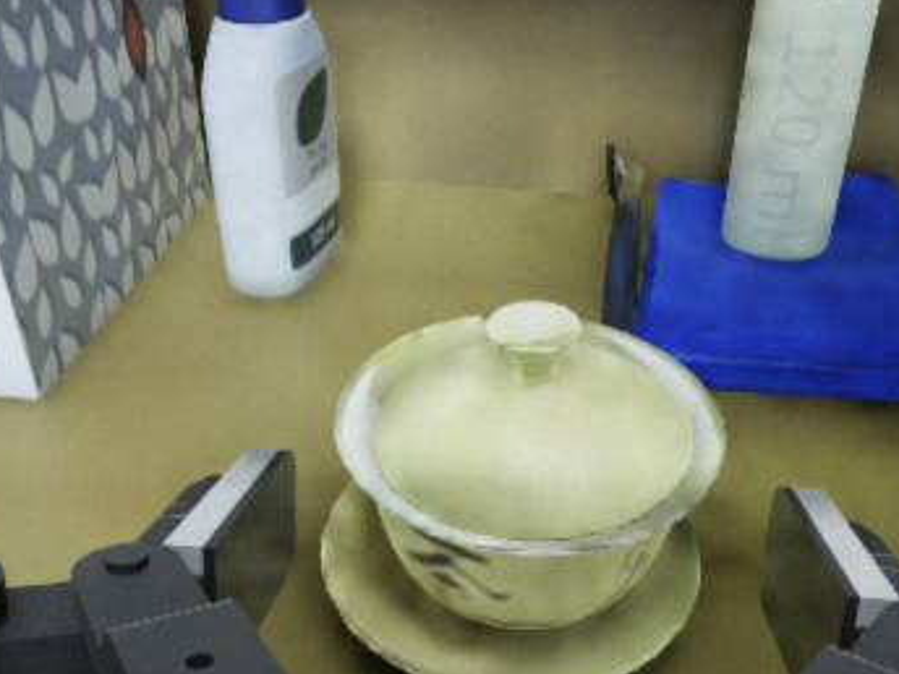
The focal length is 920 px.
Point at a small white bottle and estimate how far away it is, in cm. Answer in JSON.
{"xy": [294, 160], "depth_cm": 34.0}
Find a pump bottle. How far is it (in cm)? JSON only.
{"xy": [793, 163], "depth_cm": 36.8}
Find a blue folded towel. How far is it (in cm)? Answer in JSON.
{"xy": [819, 322], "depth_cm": 32.4}
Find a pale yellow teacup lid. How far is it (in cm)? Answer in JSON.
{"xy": [484, 414], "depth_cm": 19.9}
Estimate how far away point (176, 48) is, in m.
0.390
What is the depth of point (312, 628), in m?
0.234
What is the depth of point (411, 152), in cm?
46.2
